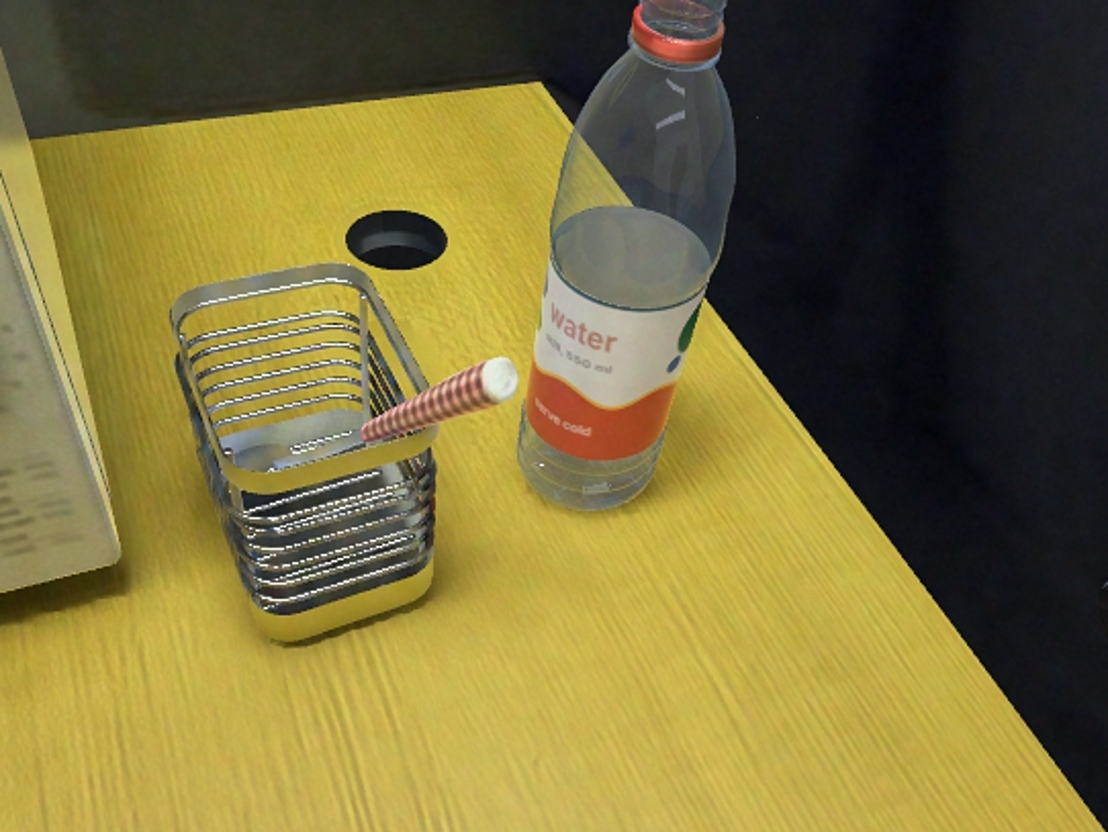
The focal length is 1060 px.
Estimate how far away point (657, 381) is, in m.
0.423
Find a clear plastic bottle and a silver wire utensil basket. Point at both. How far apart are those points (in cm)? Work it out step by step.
Clear plastic bottle: at (681, 172), depth ≈ 35.4 cm
Silver wire utensil basket: at (321, 520), depth ≈ 37.1 cm
Offset in the image plane ≈ 17.0 cm
Depth offset = 37.1 - 35.4 = 1.7 cm
Distance = √(offset in the image plane² + depth offset²) = √(17.0² + 1.7²) = 17.1 cm
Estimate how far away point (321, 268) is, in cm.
41.8
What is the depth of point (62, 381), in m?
0.344
